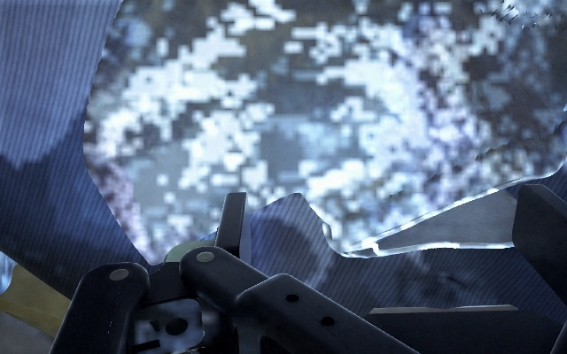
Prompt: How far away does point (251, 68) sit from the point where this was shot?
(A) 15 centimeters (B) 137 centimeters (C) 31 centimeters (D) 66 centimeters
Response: (A)

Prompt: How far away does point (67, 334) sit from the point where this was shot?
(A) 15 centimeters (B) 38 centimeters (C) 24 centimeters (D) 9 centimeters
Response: (D)

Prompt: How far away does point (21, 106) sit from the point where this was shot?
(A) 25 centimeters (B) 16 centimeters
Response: (A)

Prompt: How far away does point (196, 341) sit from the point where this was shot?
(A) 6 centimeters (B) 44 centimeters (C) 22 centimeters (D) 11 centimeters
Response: (D)

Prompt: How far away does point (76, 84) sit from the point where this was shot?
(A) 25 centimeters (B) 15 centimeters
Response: (A)

